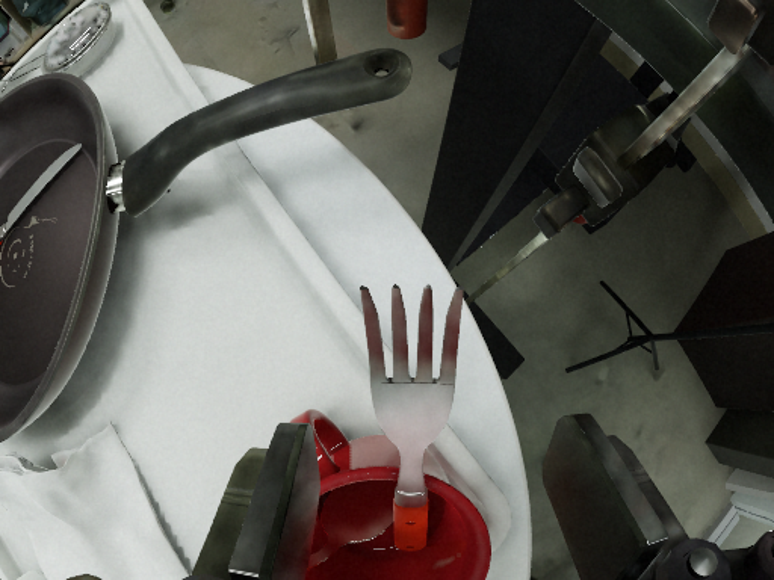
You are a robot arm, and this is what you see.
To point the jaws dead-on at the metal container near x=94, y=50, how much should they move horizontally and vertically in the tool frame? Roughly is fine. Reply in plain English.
12 inches to the left and 8 inches up to line up with the metal container near x=94, y=50.
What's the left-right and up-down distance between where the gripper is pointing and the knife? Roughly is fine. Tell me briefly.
14 inches to the left and 1 inch up.
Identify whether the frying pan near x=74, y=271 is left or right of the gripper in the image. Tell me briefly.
The answer is left.
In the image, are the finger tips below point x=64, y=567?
Nope.
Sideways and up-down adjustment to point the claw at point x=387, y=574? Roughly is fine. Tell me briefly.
Adjust 0 inches to the left and 6 inches down.
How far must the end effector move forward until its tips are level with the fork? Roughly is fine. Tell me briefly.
1 inch along the approach axis.
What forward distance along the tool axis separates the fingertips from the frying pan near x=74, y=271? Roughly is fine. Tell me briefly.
6 inches in the pointing direction.
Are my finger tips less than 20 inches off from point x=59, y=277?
yep
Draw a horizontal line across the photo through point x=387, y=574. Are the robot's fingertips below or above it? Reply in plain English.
In the photo, the robot's fingertips are above point x=387, y=574.
